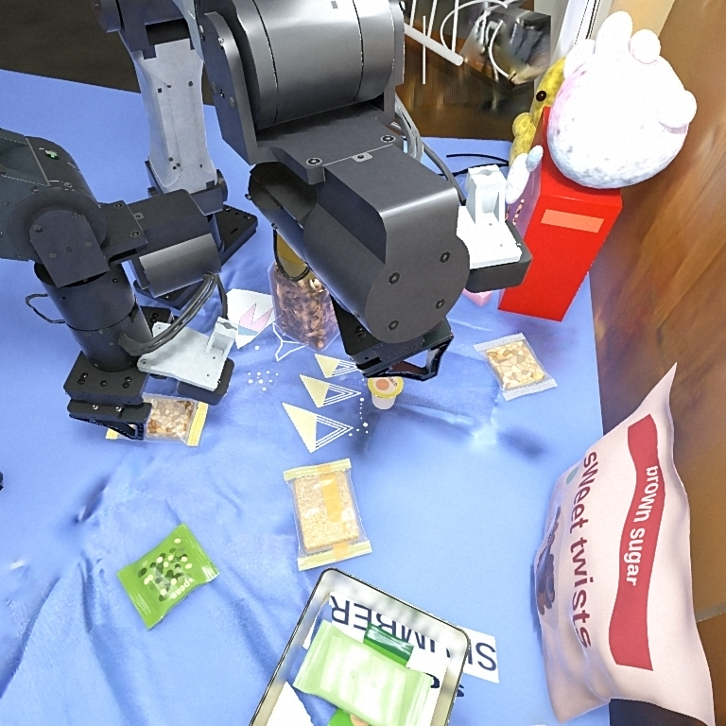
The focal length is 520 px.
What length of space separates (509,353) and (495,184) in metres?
0.35

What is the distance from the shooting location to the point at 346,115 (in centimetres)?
25.2

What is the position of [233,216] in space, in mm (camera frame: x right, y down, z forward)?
(-193, -217, 766)

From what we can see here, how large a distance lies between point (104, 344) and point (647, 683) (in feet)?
1.45

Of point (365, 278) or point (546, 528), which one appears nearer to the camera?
point (365, 278)

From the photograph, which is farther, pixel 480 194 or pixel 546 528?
pixel 546 528

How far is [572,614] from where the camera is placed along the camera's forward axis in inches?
14.70

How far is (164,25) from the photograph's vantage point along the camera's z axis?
0.42 metres

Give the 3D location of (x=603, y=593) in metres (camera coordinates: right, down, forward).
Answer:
(0.165, 0.158, 0.352)

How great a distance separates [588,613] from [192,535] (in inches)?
13.84

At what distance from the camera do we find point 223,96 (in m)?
0.23

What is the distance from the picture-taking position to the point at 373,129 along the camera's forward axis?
0.24 metres

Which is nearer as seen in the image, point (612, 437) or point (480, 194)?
point (480, 194)

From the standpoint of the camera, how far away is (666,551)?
33.2 centimetres

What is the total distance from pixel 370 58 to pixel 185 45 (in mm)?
281

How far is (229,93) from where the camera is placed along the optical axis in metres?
0.22

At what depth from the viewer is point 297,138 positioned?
0.777 ft
